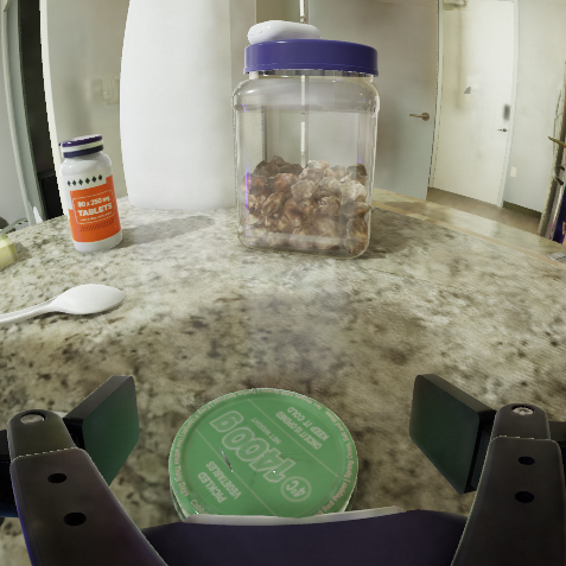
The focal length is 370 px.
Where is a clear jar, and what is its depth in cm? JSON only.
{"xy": [310, 137], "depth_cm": 25.1}
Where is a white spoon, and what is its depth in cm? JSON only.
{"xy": [68, 301], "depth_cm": 22.7}
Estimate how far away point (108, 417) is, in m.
0.080
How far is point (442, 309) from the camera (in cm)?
22.7
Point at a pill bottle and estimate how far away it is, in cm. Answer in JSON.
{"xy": [102, 214], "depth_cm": 30.9}
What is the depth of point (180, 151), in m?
0.386
